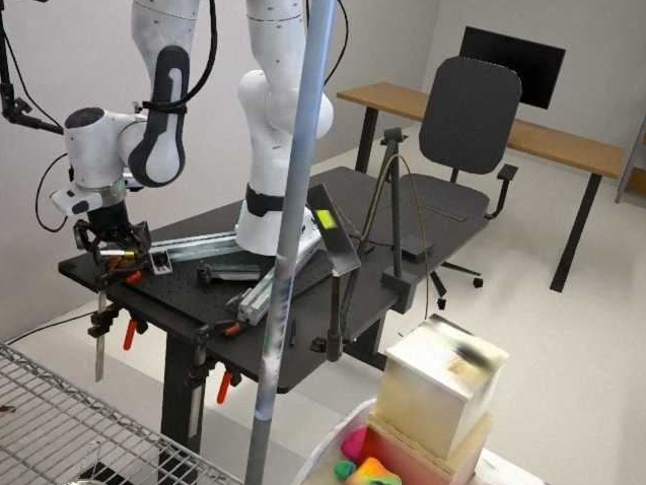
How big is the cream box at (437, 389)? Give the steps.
Actual span ≈ 16.5 cm
Opposite edges: (402, 441), (475, 334)
Span in pixels = √((475 - 402)² + (441 - 334)²) = 130 px
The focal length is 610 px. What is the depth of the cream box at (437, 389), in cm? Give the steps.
Depth = focal length × actual span / span in pixels = 610 × 16.5 / 130 = 77.4 cm
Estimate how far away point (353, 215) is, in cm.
189.1
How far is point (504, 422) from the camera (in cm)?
232.0
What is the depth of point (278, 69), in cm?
122.0
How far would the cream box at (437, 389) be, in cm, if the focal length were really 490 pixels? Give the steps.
Depth = focal length × actual span / span in pixels = 490 × 16.5 / 130 = 62.2 cm
